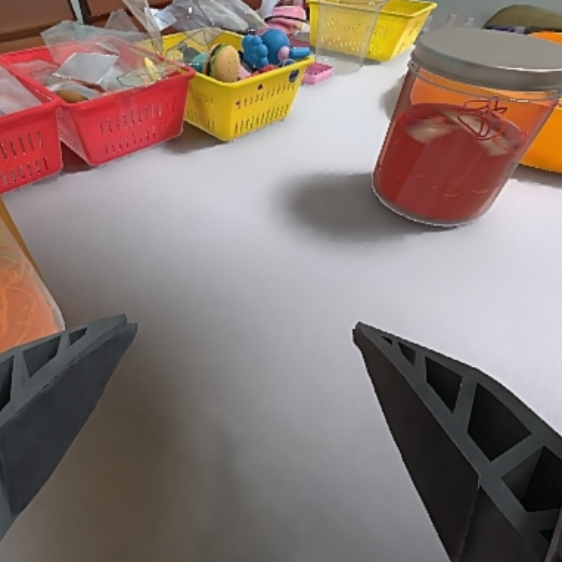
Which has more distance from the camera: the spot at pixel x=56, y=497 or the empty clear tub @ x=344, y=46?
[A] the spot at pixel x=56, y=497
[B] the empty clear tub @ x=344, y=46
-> B
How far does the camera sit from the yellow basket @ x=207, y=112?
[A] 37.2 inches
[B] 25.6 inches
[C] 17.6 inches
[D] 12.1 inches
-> D
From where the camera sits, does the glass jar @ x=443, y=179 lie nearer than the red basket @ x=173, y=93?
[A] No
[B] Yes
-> B
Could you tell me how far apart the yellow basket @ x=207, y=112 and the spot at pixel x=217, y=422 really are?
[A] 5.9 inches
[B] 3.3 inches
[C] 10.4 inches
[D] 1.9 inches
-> C
